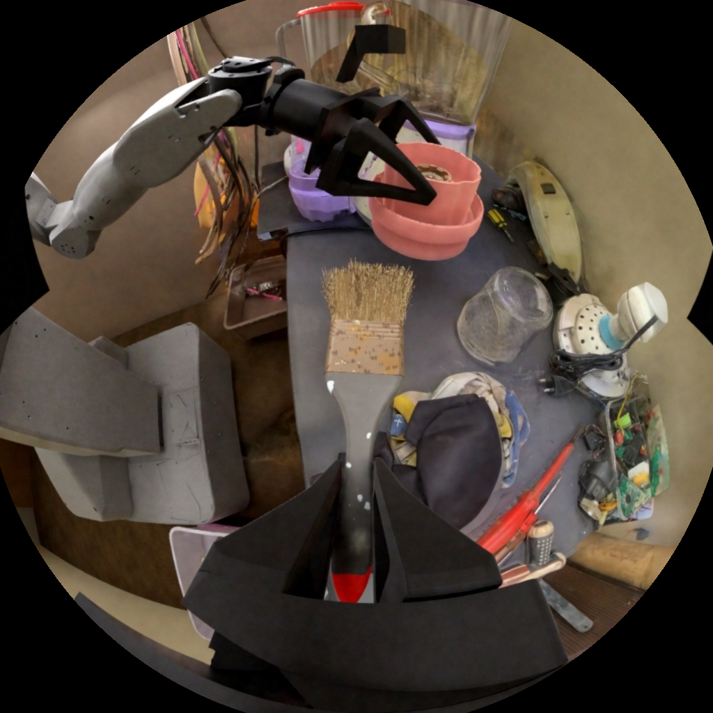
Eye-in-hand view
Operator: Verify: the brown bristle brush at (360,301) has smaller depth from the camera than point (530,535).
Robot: Yes.
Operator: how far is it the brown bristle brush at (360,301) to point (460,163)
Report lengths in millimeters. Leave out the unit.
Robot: 182
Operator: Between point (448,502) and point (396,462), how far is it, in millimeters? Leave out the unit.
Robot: 67
